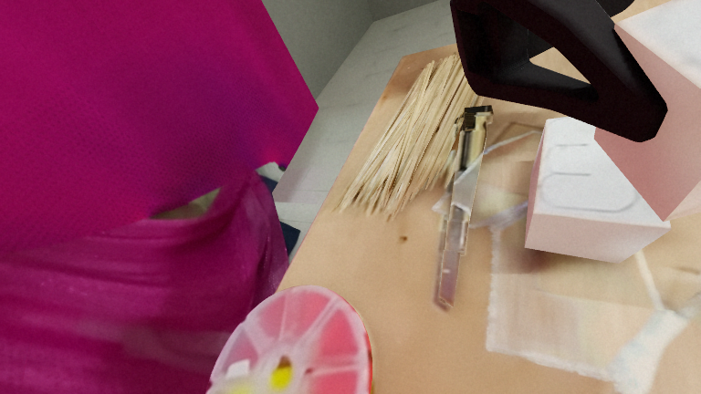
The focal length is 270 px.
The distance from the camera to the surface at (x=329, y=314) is one hundred seventy-four millimetres.
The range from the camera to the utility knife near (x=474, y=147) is two hundred forty-three millimetres.
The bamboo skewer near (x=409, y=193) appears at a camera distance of two hundred forty-two millimetres.
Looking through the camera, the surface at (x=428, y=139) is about two hundred seventy-eight millimetres away.
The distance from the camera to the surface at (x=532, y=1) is seventy-seven millimetres.
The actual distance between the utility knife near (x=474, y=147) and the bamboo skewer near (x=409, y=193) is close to seventy-one millimetres.
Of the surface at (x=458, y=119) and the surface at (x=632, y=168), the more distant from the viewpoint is the surface at (x=458, y=119).
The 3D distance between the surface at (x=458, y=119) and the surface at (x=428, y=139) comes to forty-one millimetres.
